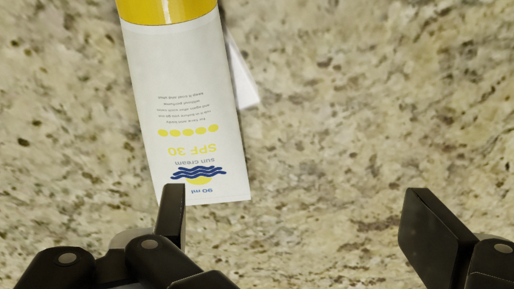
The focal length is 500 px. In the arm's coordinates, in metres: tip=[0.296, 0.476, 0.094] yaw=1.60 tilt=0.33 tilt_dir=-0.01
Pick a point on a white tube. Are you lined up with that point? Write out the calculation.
White tube: pixel (158, 51)
Spot straight below the gripper: (269, 59)
Offset right in the image ≈ -0.052 m
Offset up in the image ≈ 0.018 m
Image right, in the arm's axes = (cos(yaw), sin(yaw)) = (cos(1.60), sin(1.60)) = (-0.029, 1.000)
Image up, in the arm's axes = (-sin(yaw), cos(yaw)) = (-1.000, -0.029)
Move = offset right × image right + offset up × image up = -0.052 × (-0.029, 1.000) + 0.018 × (-1.000, -0.029) = (-0.016, -0.053) m
Target = tip + move = (0.296, 0.476) + (-0.016, -0.053) = (0.280, 0.423) m
Length of the move = √((-0.016)² + (-0.053)²) = 0.055 m
Lined up (within 0.02 m)? 0.055 ≥ 0.02, so no
